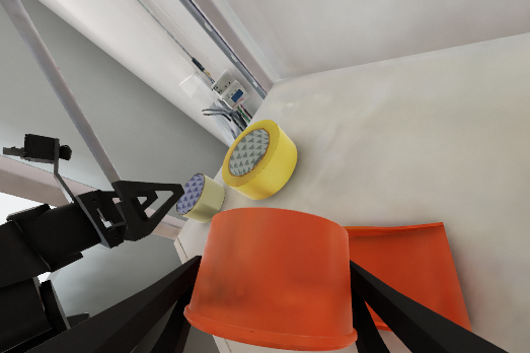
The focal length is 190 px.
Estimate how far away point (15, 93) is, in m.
1.025
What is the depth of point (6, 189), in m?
0.241
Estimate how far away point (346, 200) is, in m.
0.195
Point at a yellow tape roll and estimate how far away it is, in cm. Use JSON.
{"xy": [277, 172], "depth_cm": 24.3}
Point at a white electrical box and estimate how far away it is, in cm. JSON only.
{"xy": [228, 87], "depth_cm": 52.2}
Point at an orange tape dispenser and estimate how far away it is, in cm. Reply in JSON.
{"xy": [279, 259], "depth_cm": 6.5}
